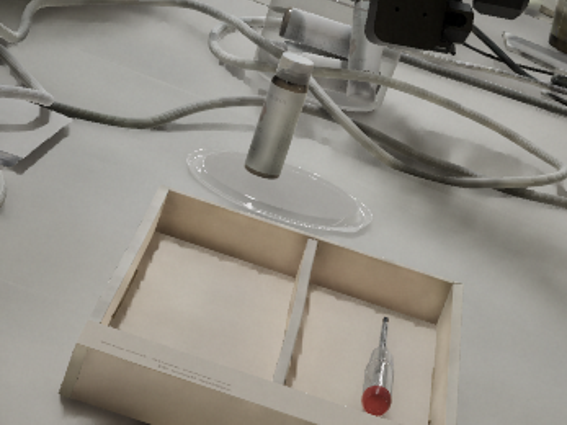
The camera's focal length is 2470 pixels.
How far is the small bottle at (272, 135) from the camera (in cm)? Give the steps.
Real size ≈ 6.3 cm
Opposite edges: (259, 176), (290, 82)
Apparent size = sqrt((290 - 259)^2 + (176 - 82)^2) = 99 px
Distance from the camera = focal length * real size / apparent size = 2470 * 6.3 / 99 = 157.2 cm
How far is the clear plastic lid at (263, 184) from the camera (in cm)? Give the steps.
Real size ≈ 12.2 cm
Opposite edges: (186, 159), (370, 220)
Apparent size = sqrt((370 - 186)^2 + (220 - 159)^2) = 194 px
Distance from the camera = focal length * real size / apparent size = 2470 * 12.2 / 194 = 155.3 cm
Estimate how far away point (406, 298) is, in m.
1.394
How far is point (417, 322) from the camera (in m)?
1.390
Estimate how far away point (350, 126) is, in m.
1.690
